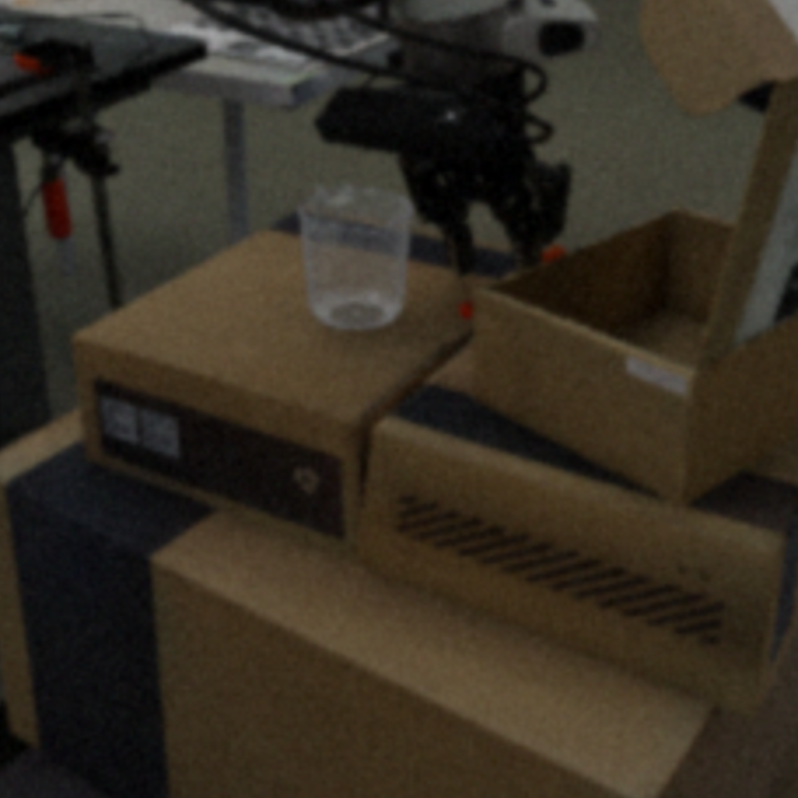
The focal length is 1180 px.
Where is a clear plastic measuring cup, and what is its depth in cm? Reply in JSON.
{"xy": [369, 267], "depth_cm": 81.8}
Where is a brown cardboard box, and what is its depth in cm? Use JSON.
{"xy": [449, 467], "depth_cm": 70.0}
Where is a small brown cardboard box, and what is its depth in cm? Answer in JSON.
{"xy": [691, 327], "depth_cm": 82.6}
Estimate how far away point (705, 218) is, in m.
0.804
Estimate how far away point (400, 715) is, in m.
0.692
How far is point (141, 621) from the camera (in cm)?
83.1
